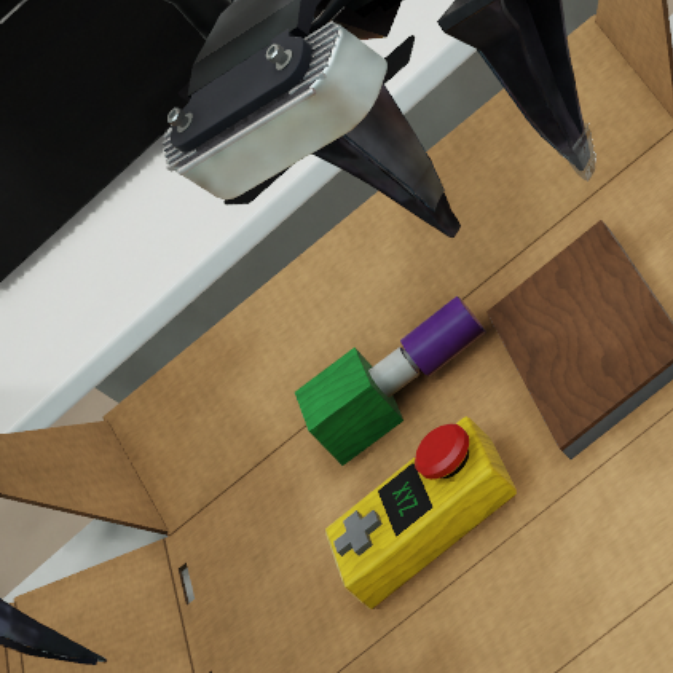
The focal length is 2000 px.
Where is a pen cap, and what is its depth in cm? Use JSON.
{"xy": [461, 329], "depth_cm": 80.7}
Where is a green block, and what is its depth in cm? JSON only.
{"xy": [346, 405], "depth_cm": 80.1}
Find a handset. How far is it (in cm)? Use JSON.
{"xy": [439, 496], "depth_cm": 73.7}
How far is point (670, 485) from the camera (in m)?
0.695
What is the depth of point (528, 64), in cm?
66.0
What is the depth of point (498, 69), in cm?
66.3
